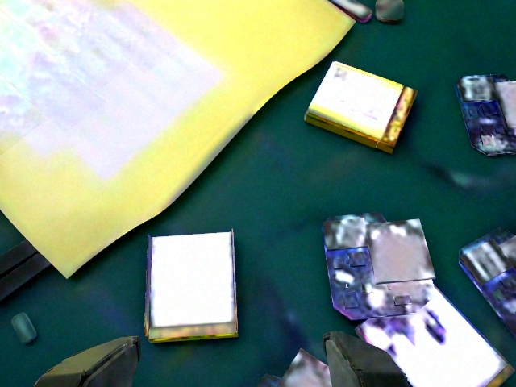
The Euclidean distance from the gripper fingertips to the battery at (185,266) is 53 millimetres.
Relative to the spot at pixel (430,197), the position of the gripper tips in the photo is lower.
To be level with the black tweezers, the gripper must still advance 53 millimetres.
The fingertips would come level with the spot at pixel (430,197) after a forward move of 70 millimetres.
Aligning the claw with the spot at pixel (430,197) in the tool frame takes 64 millimetres to the right and 9 millimetres up.
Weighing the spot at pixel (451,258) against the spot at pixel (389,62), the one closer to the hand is the spot at pixel (451,258).
